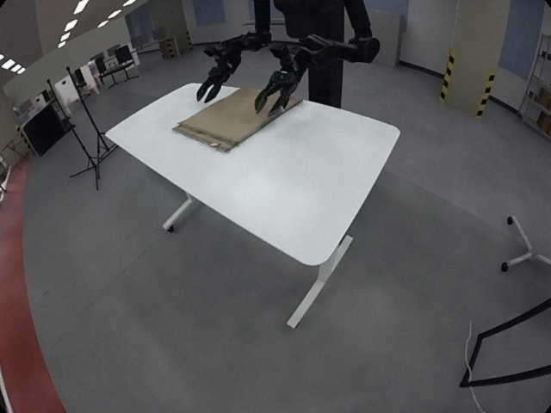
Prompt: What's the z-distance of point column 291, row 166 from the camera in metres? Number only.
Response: 0.595

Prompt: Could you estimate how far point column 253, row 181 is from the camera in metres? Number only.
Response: 0.568

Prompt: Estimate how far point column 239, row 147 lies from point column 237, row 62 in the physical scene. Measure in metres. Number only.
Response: 0.506

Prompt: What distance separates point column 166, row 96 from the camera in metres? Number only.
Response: 1.109

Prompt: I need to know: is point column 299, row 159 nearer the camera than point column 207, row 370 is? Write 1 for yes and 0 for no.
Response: 1

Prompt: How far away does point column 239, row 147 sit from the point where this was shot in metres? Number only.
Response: 0.673

